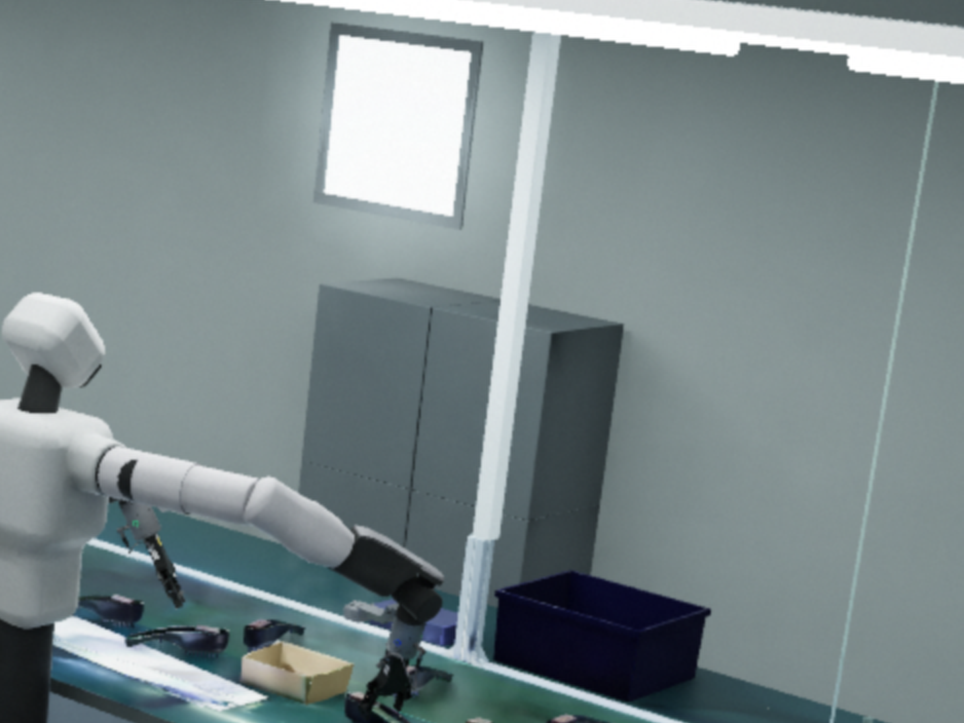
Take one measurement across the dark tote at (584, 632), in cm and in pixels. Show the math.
True size ≈ 42.8 cm
Endpoints: (497, 608), (697, 663)
Size in pixels = sqrt((697 - 497)^2 + (663 - 608)^2) = 207 px
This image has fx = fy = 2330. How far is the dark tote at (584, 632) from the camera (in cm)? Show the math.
Depth = focal length * true size / size in pixels = 2330 * 42.8 / 207 = 481.8 cm
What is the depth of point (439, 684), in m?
4.608
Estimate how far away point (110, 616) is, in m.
4.739
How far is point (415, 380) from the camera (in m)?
5.584
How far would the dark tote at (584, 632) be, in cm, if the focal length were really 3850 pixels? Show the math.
Depth = focal length * true size / size in pixels = 3850 * 42.8 / 207 = 796.0 cm
